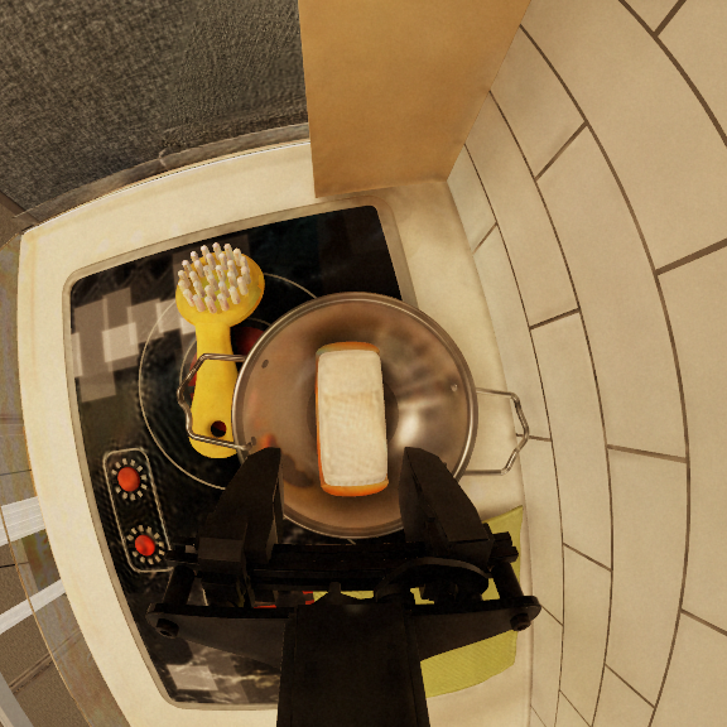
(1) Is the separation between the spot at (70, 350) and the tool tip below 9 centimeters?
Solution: nope
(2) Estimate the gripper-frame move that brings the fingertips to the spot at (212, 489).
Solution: Go 6.1 centimeters left, 3.4 centimeters down and 2.6 centimeters forward.
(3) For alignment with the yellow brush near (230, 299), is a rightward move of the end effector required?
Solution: nope
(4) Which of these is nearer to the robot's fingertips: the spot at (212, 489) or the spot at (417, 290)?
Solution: The spot at (212, 489) is the closer one.
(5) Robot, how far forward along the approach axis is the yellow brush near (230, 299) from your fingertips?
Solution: Approximately 5.3 centimeters.
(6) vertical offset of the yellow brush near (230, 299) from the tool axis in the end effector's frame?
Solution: Moving 5.1 centimeters up aligns it.
